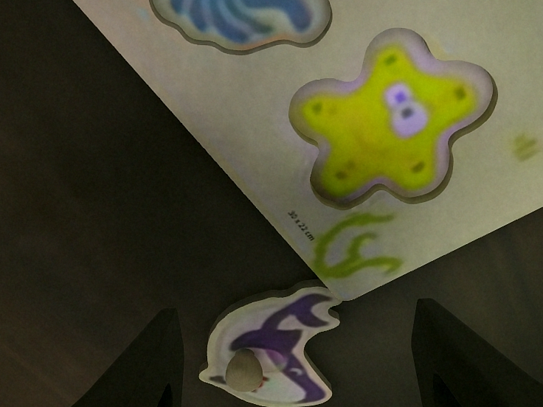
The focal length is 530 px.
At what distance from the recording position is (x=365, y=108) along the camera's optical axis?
0.134m

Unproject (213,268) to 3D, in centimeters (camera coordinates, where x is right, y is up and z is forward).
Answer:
(-1.8, -2.1, 16.9)

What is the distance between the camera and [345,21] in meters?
0.119

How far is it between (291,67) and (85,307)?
10.8 cm

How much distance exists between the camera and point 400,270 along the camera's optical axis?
16.0 cm

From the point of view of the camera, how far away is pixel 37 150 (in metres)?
0.143

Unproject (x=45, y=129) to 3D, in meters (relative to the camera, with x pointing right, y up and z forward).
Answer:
(-0.060, 0.020, 0.140)

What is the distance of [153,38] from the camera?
12.0 cm

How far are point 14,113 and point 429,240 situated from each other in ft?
0.390

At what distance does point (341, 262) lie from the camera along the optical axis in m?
0.158

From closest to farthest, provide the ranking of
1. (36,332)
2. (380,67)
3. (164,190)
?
(380,67) → (164,190) → (36,332)

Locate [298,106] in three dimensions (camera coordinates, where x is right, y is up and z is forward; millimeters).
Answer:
(7, 25, 134)

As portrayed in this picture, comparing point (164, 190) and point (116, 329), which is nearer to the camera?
point (164, 190)

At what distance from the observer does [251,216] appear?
0.157m

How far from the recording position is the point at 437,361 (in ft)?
0.315

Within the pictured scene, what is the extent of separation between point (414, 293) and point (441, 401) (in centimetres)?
8.0

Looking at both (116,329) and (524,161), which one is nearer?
(524,161)

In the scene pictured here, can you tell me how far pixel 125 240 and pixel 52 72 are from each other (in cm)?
5.4

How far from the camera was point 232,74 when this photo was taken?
0.411 ft

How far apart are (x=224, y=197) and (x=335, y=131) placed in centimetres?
3.8

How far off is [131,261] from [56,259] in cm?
2.3

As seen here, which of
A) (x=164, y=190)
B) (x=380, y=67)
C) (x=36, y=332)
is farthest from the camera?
(x=36, y=332)

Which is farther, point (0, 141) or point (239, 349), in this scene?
point (239, 349)
